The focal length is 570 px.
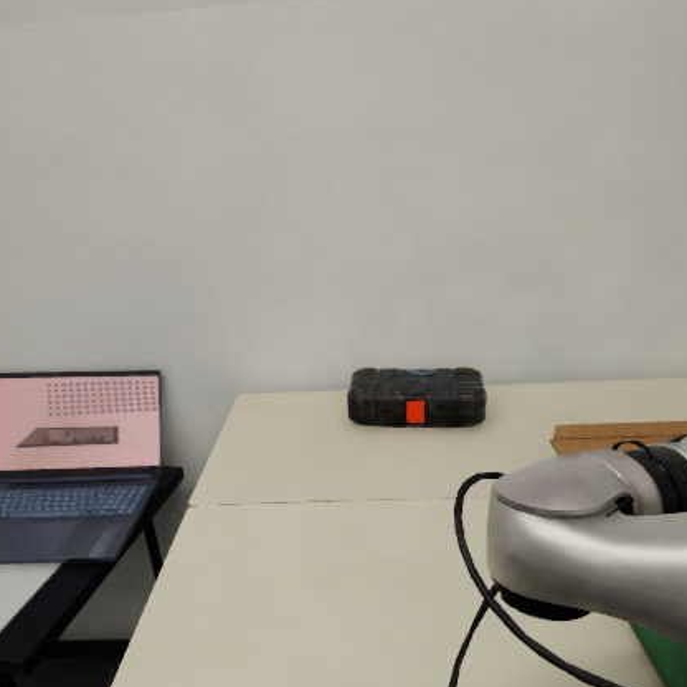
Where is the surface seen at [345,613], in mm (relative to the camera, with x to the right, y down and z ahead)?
(3, 309, 621)

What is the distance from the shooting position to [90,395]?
1226mm

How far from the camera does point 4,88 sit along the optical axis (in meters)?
1.068

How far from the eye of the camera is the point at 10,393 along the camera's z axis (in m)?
1.232

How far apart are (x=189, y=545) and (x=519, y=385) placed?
753mm

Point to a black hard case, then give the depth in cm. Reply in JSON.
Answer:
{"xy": [388, 393], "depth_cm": 102.8}

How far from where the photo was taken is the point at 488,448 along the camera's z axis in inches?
37.71

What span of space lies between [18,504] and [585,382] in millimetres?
1192

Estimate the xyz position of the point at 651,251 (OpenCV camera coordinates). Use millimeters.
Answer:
(583, -167, 1127)

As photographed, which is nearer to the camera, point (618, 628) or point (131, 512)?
point (618, 628)

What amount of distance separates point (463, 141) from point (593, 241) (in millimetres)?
314

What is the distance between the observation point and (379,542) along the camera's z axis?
737 mm

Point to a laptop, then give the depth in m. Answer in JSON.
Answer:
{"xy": [80, 425], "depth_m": 1.218}

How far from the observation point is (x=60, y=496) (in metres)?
1.144

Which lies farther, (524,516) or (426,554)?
(426,554)

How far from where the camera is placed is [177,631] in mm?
604

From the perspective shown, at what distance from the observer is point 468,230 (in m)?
1.124

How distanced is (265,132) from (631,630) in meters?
0.953

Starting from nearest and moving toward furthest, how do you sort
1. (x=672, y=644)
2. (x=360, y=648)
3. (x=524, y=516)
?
(x=524, y=516), (x=672, y=644), (x=360, y=648)
